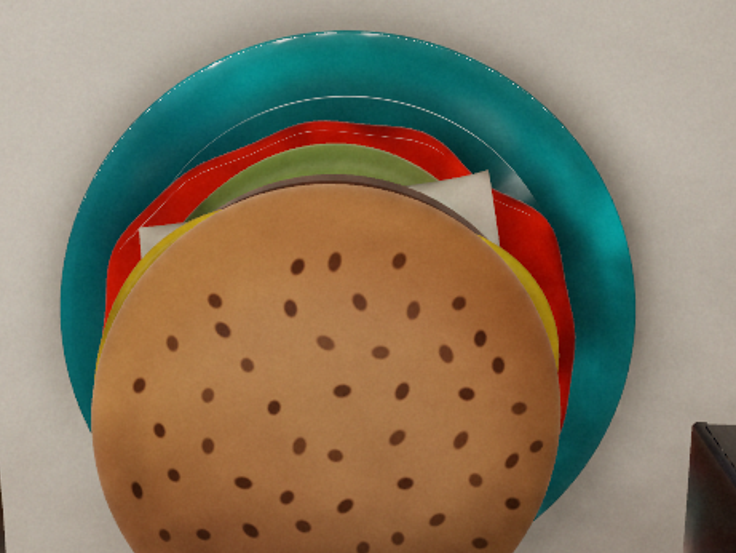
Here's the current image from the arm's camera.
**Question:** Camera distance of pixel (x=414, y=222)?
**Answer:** 0.156 metres from the camera.

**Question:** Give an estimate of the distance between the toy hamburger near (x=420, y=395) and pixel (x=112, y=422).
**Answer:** The distance is about 0.042 metres.

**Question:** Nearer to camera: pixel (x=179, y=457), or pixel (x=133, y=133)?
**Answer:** Pixel (x=179, y=457) is closer.

